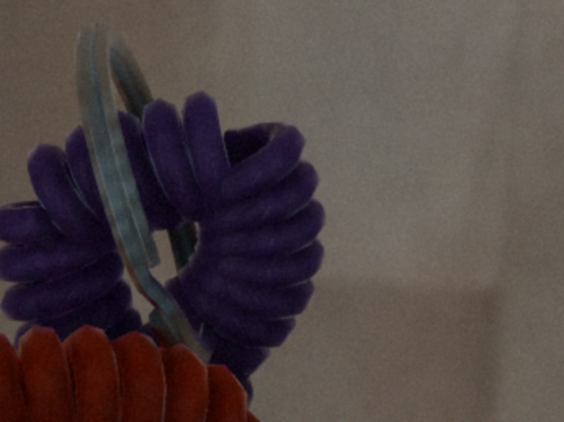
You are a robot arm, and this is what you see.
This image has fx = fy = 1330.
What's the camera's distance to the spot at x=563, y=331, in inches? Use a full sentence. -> The camera is separated from the spot at x=563, y=331 by 8.4 inches.
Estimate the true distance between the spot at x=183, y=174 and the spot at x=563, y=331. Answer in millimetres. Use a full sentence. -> The direct distance between the spot at x=183, y=174 and the spot at x=563, y=331 works out to 130 millimetres.
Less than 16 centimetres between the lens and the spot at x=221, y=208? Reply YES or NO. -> YES.
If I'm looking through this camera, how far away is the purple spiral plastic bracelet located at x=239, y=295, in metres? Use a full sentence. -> The depth of the purple spiral plastic bracelet located at x=239, y=295 is 0.097 metres.
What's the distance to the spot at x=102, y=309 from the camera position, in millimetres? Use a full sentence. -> In camera coordinates, the spot at x=102, y=309 has a depth of 100 millimetres.
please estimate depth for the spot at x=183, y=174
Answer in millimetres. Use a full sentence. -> The spot at x=183, y=174 lies at roughly 96 millimetres from the camera.
